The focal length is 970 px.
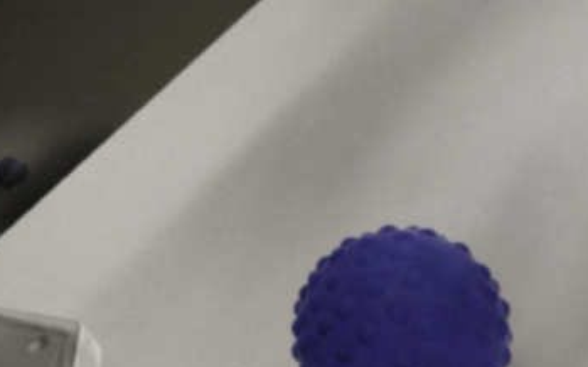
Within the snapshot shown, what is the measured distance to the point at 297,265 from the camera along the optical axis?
0.488m

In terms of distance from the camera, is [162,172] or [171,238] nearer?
[171,238]

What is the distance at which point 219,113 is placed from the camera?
2.015 ft

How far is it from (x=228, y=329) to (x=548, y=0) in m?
0.286

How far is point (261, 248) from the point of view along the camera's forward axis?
506 mm

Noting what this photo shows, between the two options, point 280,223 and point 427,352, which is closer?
point 427,352

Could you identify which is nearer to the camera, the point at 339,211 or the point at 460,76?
the point at 339,211

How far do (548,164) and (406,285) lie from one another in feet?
0.568

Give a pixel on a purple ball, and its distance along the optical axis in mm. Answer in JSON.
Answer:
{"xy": [415, 292], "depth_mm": 339}

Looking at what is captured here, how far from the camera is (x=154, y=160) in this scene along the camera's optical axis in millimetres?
599

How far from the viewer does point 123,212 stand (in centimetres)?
57.0

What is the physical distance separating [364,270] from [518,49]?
26.1 cm

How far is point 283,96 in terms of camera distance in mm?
604

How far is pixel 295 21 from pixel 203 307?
0.255 metres

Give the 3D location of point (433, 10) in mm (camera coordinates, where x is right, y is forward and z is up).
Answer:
(90, 621, 110)

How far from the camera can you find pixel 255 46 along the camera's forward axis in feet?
2.169

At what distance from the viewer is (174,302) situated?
1.633ft

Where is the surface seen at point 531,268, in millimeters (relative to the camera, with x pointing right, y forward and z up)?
(108, 435, -39)
